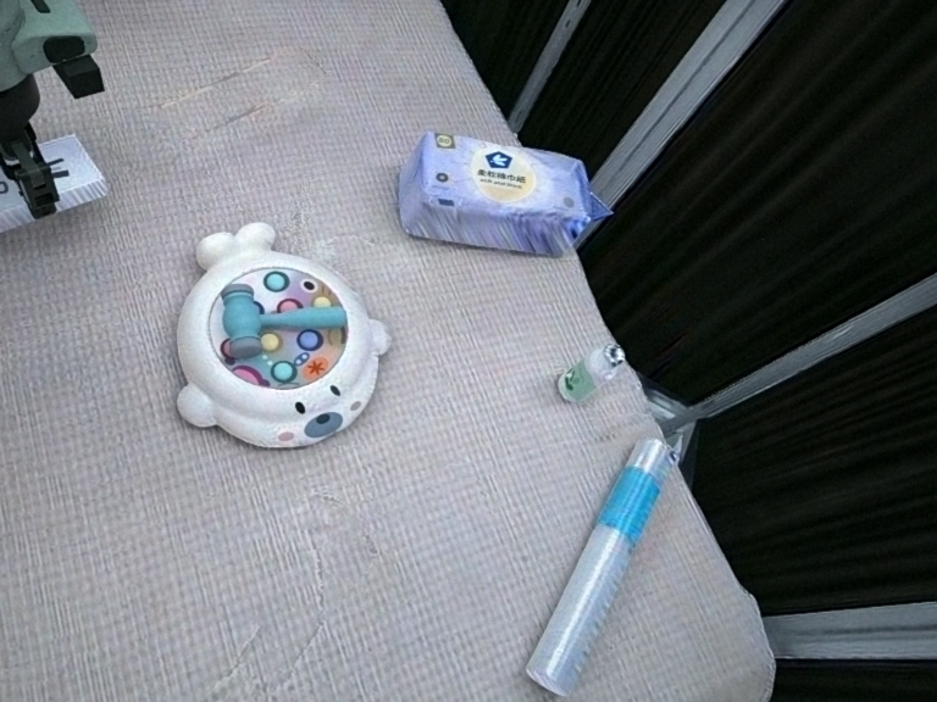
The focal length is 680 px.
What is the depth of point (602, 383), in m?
0.76
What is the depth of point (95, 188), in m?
0.68
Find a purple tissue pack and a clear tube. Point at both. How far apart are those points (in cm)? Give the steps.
Purple tissue pack: at (488, 183), depth ~ 79.6 cm
Clear tube: at (589, 595), depth ~ 67.5 cm
Difference across the image ~ 45.3 cm
Depth difference = 79.6 - 67.5 = 12.1 cm
Total distance = sqrt(difference across the image**2 + depth difference**2) = sqrt(45.3**2 + 12.1**2) = 46.9 cm
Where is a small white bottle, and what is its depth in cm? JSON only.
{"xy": [578, 374], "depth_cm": 77.0}
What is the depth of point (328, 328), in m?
0.70
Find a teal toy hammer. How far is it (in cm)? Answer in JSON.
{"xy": [242, 307], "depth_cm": 64.9}
